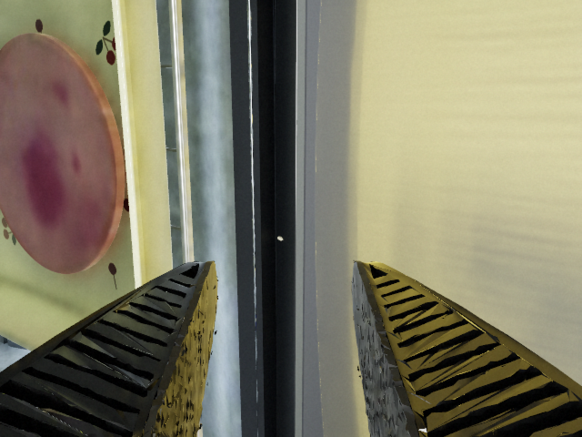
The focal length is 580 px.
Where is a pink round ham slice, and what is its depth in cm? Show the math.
Position in the image: (40, 147)
Edge pixels: (62, 41), (62, 274)
Span in pixels = 274 - 41 = 233 px
Real span: about 8.5 cm
Depth = focal length * real span / span in pixels = 580 * 8.5 / 233 = 21.2 cm
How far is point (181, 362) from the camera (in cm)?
8.4
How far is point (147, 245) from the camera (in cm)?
16.7
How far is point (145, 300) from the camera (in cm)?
9.4
